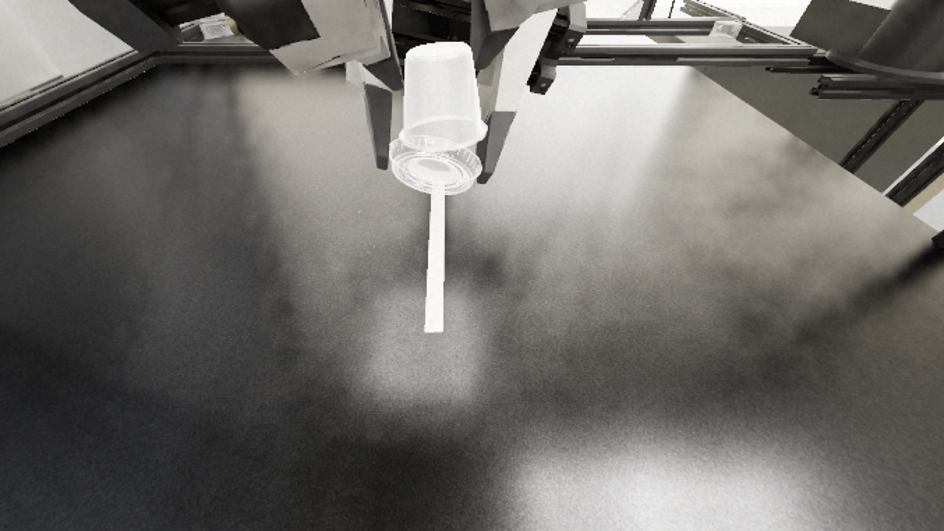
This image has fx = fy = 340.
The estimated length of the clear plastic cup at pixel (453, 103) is 4.8cm.
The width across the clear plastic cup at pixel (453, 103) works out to 3.3cm.
